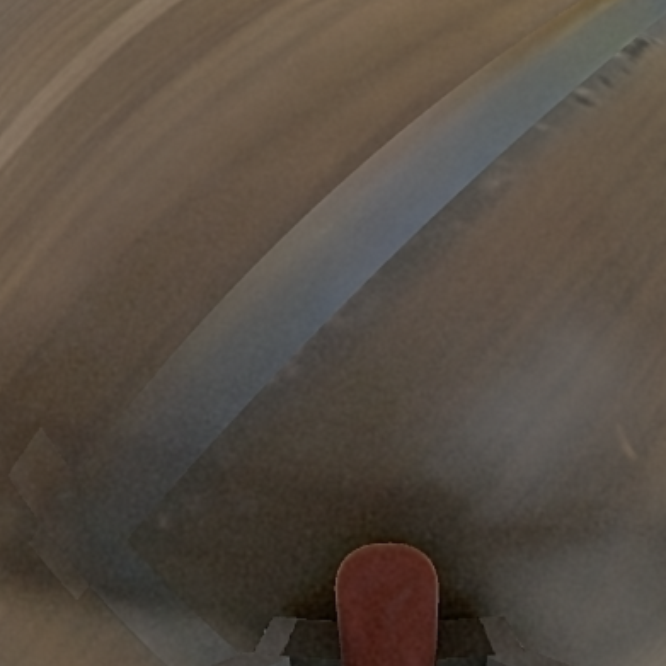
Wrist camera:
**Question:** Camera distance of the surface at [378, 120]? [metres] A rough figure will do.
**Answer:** 0.09 metres

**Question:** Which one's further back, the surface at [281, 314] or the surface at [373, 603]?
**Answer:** the surface at [281, 314]

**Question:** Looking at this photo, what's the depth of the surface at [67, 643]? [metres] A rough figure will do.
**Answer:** 0.08 metres

